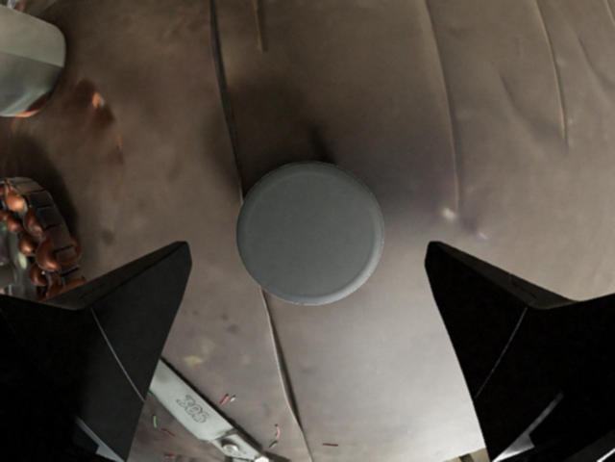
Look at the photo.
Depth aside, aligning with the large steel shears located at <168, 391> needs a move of 4.5 in left and 6.0 in down.
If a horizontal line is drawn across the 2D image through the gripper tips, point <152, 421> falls below it.
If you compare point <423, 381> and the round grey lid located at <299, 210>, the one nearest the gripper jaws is the round grey lid located at <299, 210>.
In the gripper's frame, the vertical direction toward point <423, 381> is down.
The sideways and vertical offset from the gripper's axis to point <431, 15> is 3.0 in right and 4.5 in up.
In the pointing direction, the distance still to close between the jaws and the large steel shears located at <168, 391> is 1.3 in.
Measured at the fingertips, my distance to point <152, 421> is 10.4 in.
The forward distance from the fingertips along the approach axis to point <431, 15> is 3.7 in.
